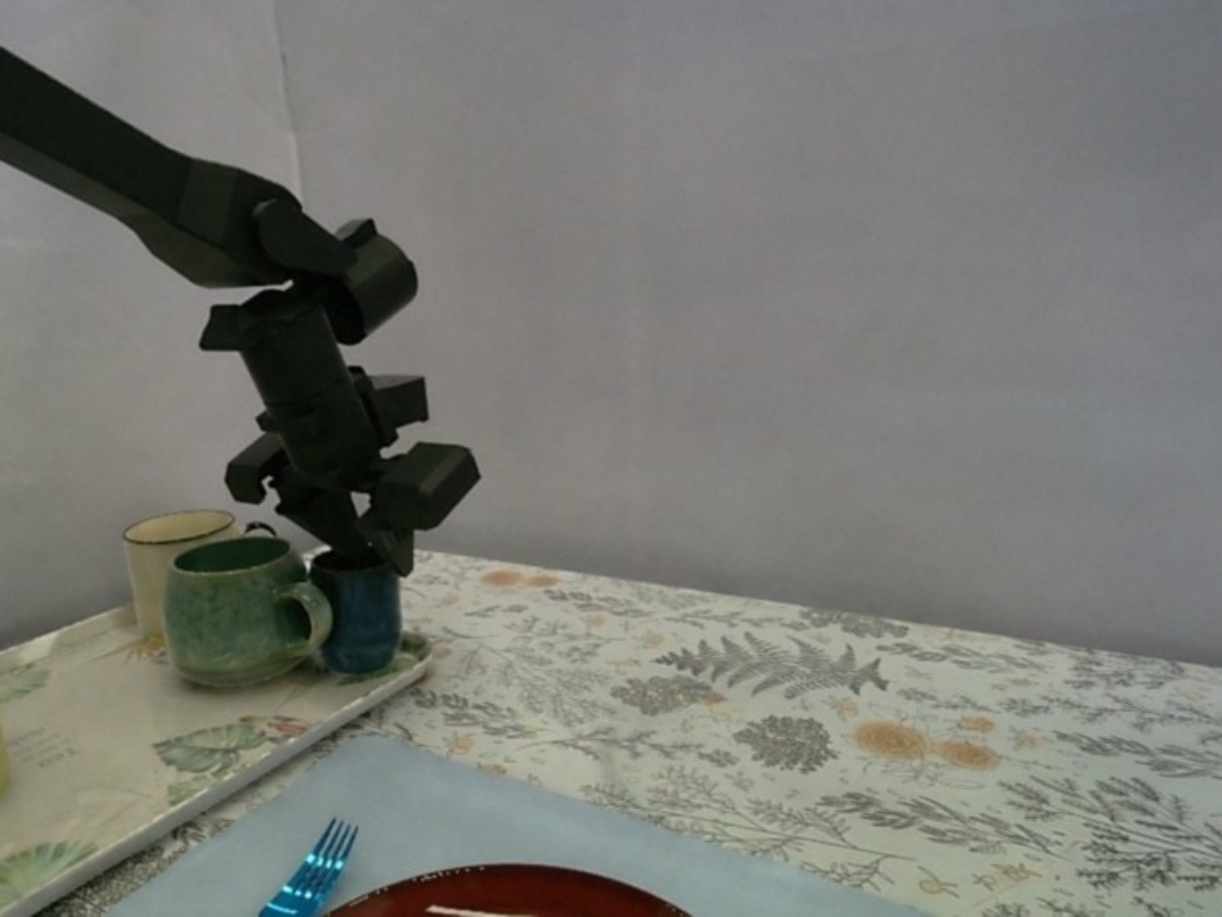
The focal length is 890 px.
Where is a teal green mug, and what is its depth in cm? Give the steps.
Location: (256, 615)
Edges: (162, 629), (319, 589)
Apparent size = √((319 - 162)² + (629 - 589)²) = 162 px
True size ≈ 11.9 cm
Depth = focal length · true size / apparent size = 890 · 11.9 / 162 = 65.4 cm
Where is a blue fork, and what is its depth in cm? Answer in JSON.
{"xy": [288, 898], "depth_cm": 42.3}
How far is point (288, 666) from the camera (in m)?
0.647
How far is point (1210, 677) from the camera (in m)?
0.577
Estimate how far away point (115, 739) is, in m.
0.581
